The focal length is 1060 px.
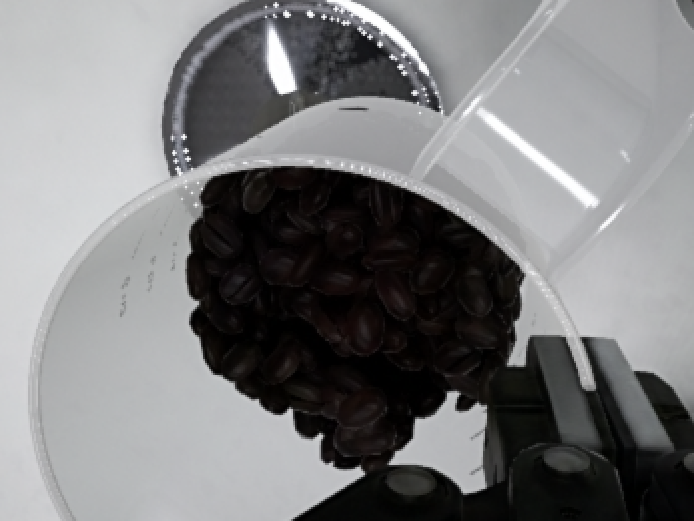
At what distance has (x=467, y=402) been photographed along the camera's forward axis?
20.2cm

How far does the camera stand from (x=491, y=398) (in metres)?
0.15

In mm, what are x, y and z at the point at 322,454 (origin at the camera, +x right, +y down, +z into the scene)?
(-5, 38, 214)

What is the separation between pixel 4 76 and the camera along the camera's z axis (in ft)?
1.24

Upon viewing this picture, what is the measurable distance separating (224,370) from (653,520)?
10.1 centimetres

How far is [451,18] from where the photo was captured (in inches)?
13.65

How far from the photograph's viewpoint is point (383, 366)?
0.22 m

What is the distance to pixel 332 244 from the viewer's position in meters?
0.19

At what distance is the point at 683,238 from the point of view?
1.179ft

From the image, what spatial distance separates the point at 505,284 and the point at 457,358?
0.64 inches

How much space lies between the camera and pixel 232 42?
35.9cm

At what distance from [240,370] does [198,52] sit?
0.602ft

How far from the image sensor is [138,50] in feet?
1.20

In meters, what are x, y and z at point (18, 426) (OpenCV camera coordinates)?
(-0.128, 0.065, 0.423)

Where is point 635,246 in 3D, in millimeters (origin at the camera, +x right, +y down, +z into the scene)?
(99, -5, 363)
